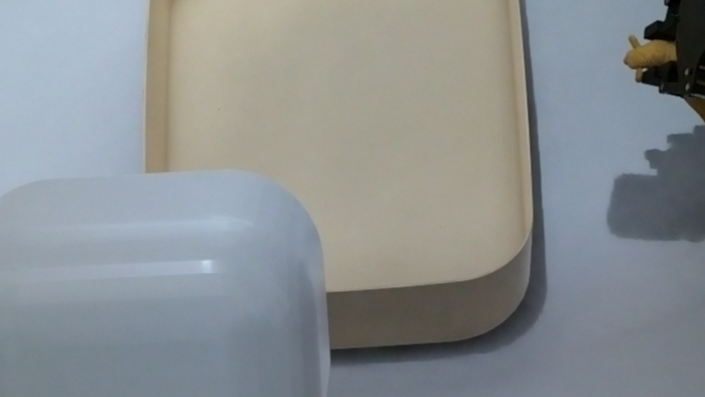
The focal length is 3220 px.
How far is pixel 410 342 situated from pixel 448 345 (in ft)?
0.101

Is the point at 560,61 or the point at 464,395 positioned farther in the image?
the point at 560,61

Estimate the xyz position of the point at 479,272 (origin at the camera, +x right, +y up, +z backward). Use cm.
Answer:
(8.2, -4.8, -207.8)

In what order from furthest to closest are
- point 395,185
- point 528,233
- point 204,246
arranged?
1. point 395,185
2. point 528,233
3. point 204,246

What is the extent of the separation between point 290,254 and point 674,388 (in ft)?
2.653

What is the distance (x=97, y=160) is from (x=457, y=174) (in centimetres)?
24.4

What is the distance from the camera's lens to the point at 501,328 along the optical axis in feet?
6.733

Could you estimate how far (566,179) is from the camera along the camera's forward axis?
6.973 feet

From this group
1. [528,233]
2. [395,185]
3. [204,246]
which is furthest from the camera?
[395,185]

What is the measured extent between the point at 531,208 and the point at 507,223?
3.60 inches

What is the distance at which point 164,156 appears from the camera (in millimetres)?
2133

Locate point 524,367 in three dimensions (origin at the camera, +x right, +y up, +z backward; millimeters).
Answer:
(108, -107, -2032)

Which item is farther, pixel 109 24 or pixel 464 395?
pixel 109 24

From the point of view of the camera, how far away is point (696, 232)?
2090 mm

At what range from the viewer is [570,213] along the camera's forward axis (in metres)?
2.107

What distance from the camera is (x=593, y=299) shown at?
6.763ft

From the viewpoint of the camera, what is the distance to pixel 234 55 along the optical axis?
221.2 centimetres

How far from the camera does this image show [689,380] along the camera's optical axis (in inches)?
79.38

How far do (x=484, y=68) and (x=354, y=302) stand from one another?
0.873 feet

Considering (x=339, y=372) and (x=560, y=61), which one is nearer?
(x=339, y=372)

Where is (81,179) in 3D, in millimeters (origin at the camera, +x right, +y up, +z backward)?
(-111, 8, -1321)

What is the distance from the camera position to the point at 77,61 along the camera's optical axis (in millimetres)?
2223

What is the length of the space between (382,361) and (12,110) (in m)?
0.338
